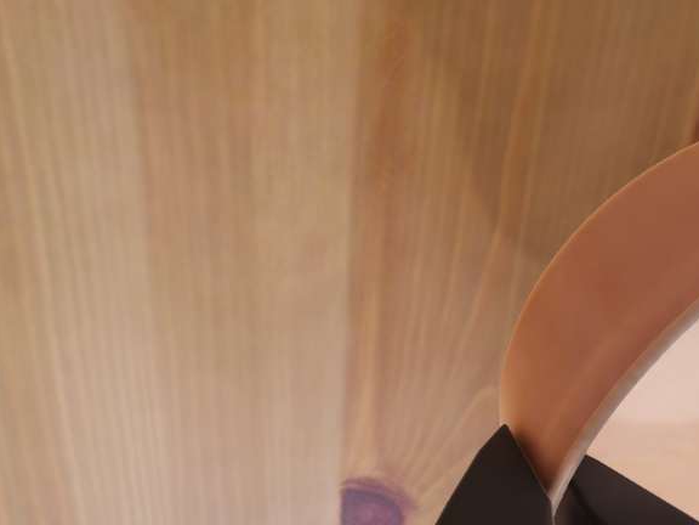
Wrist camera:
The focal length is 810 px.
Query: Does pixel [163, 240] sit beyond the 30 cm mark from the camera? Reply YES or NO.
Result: NO.
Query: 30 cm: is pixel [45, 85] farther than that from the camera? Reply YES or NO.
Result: NO.
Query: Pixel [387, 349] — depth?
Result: Around 21.4 cm.
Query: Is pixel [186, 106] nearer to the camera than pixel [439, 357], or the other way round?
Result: Pixel [186, 106].
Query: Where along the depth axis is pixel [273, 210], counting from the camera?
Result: Around 18.5 cm.
